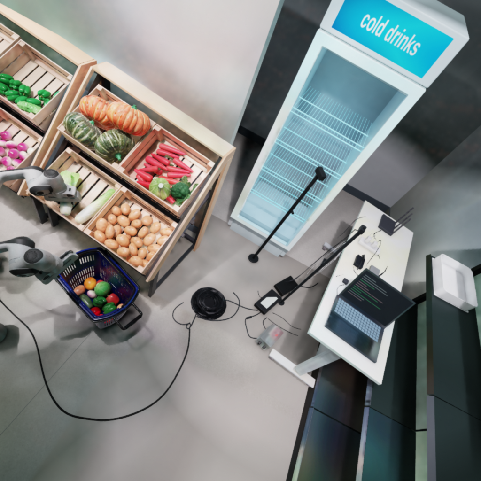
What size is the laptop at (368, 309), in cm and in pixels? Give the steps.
Real span ≈ 41.8 cm
Edge pixels: (346, 342), (388, 283)
Span in pixels = sqrt((388 - 346)^2 + (342 - 283)^2) = 72 px
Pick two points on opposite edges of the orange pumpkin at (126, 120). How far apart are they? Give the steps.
Real span ≈ 17.0 cm
Edge pixels: (122, 130), (135, 104)
Span in pixels = sqrt((135 - 122)^2 + (130 - 104)^2) = 29 px
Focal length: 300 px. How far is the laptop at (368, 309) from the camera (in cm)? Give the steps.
Depth = focal length * real span / span in pixels = 300 * 41.8 / 72 = 174.2 cm
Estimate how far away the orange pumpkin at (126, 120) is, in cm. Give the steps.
Depth = focal length * real span / span in pixels = 300 * 17.0 / 29 = 175.9 cm
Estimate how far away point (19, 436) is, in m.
1.60
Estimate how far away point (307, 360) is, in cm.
202.8
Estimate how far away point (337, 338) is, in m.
1.71
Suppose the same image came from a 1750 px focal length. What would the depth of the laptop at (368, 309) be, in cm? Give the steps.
Depth = focal length * real span / span in pixels = 1750 * 41.8 / 72 = 1016.0 cm
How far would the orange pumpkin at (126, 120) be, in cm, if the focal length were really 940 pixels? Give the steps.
Depth = focal length * real span / span in pixels = 940 * 17.0 / 29 = 551.0 cm
